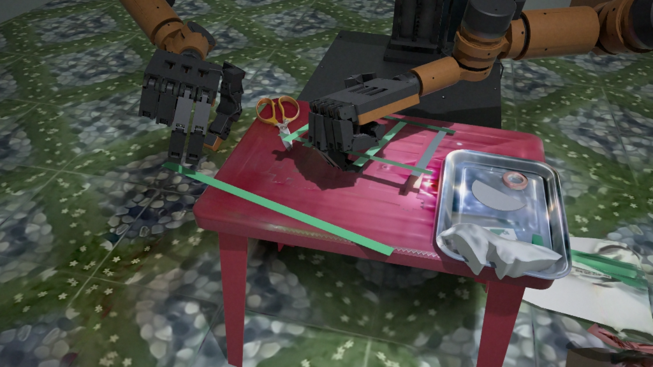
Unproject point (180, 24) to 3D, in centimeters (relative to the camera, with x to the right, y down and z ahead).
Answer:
(-32.7, -35.5, 111.5)

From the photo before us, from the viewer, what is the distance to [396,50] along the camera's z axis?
1.565m

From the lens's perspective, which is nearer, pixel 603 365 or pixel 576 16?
pixel 576 16

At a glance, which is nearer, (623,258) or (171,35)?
(171,35)

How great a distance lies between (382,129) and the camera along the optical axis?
31.87 inches

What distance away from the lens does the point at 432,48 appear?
59.43 inches

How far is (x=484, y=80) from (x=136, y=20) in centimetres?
94.2

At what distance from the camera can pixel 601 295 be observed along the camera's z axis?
126.7cm

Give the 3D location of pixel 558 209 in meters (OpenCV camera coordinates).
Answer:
(0.398, 0.045, 0.858)

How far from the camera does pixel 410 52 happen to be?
1.555 m

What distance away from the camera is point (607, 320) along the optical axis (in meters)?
1.247

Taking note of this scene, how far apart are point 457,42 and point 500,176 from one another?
267 mm

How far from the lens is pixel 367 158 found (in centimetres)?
88.2

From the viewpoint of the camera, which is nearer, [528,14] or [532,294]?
[528,14]

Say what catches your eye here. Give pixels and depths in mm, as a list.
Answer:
- grey half disc [503,201]: 891 mm
- white crumpled rag [514,253]: 732 mm
- yellow handled scissors [284,127]: 1064 mm
- long green strip [347,235]: 825 mm

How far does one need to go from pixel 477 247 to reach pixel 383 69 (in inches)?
34.42

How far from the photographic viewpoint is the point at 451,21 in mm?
2116

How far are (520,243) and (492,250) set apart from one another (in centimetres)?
5.0
